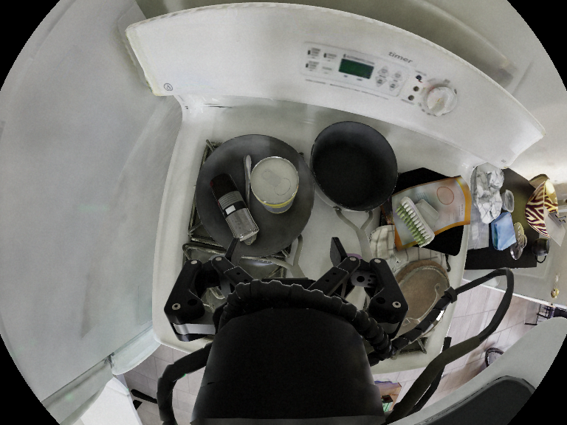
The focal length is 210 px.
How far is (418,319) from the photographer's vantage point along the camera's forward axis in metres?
0.31

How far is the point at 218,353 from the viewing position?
0.207 ft

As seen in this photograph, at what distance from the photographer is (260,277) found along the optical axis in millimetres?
424

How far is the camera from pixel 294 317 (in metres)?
0.07

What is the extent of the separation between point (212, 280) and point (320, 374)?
0.388ft

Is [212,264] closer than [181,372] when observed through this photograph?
No

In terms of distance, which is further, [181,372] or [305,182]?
[305,182]

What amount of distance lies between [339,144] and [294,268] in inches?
10.75

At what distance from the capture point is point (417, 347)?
0.40 meters

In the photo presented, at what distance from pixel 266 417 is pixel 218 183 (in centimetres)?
33.7

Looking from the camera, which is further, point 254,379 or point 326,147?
point 326,147

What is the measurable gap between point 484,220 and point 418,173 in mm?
519

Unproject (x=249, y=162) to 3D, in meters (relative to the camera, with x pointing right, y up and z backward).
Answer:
(-0.063, 0.092, -0.381)

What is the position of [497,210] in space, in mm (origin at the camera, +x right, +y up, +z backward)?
(851, 7, -536)

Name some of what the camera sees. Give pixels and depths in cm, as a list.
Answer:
- control knob [435, 102]: 22.1 cm
- grate [197, 224]: 38.1 cm
- cylindrical container [240, 216]: 33.3 cm
- scrubbing brush [422, 222]: 32.9 cm
- dark pan [365, 170]: 42.6 cm

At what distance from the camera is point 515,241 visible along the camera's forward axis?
51.5 cm

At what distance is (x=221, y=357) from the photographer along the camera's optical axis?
6.1 cm

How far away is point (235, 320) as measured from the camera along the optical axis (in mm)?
77
